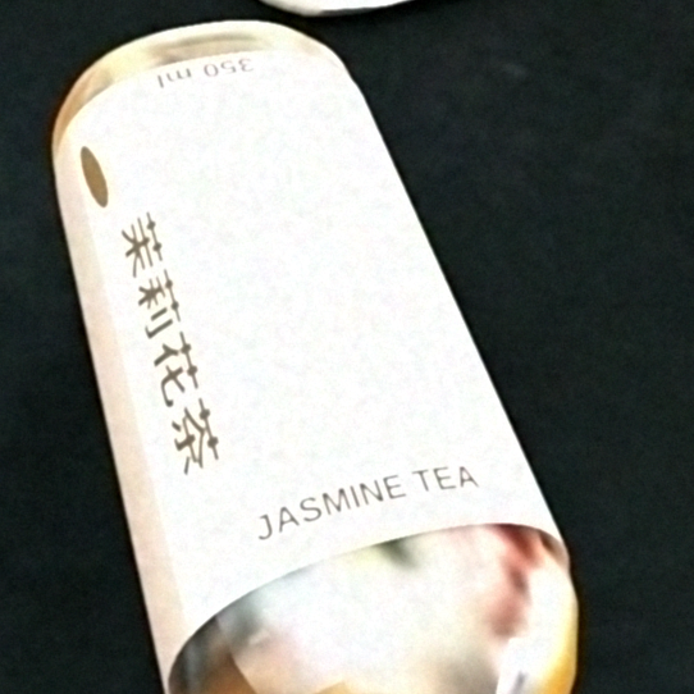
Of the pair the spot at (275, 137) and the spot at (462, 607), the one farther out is the spot at (275, 137).
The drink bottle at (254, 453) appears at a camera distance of 8 inches.
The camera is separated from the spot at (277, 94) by 10 inches.
